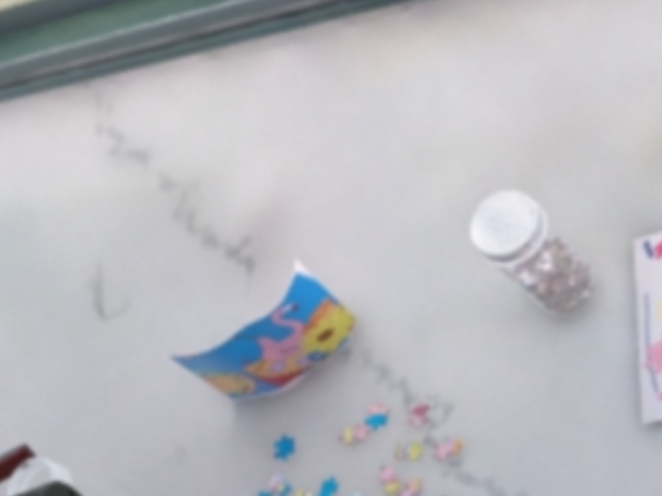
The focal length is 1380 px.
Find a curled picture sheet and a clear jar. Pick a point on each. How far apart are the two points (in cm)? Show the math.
Curled picture sheet: pixel (300, 333), depth ≈ 116.3 cm
Clear jar: pixel (547, 283), depth ≈ 104.4 cm
Difference in the image plane ≈ 19.1 cm
Depth difference = 116.3 − 104.4 = 11.9 cm
Straight-line distance = √(difference in the image plane² + depth difference²) = √(19.1² + 11.9²) = 22.5 cm
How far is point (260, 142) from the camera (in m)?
1.363
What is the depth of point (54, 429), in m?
1.356
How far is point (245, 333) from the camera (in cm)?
114.5
